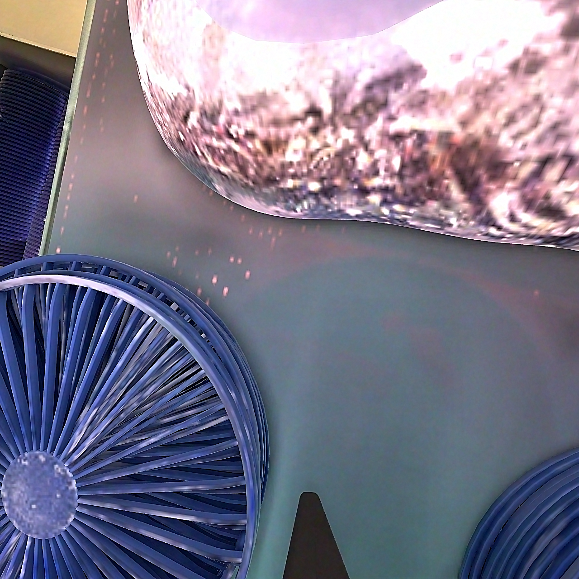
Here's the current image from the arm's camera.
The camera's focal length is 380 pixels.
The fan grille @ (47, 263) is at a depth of 14 centimeters.
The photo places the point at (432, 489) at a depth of 15 centimeters.
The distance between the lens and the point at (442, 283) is 15 centimeters.
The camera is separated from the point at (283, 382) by 16 centimeters.
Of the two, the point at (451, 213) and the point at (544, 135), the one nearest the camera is the point at (544, 135).
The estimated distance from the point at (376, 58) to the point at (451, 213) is 5 centimeters.
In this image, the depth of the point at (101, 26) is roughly 18 centimeters.
